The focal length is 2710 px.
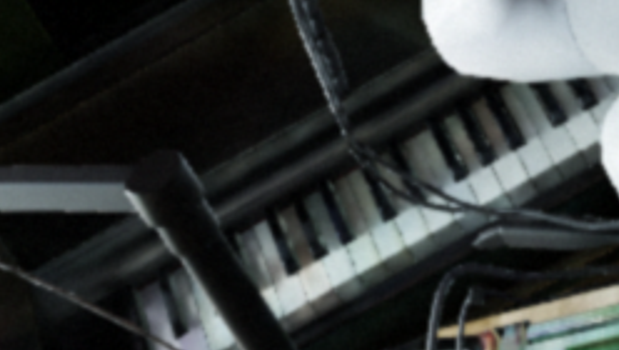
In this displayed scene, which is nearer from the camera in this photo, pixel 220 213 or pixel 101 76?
pixel 101 76

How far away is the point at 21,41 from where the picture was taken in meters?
2.424

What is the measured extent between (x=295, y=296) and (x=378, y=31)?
0.784ft

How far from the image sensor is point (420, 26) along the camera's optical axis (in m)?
2.338

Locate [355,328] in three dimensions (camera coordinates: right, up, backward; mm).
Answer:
(39, -129, -2278)

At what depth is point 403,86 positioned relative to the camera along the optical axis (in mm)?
2381

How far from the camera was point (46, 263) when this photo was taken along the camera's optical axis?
238.4cm

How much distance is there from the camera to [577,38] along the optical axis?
1.718 m

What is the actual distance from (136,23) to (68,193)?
80.0 centimetres

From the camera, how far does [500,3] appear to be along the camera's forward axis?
67.68 inches

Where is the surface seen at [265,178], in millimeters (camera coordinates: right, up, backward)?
(-39, -3, -2395)

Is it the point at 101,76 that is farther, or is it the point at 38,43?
the point at 38,43

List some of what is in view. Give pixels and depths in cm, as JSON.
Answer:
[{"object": "white key", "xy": [343, 266], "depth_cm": 229.8}]

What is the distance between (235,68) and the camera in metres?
2.317

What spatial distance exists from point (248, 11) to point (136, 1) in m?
0.190

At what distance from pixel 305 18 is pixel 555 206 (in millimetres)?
487

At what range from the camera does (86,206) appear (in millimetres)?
1661
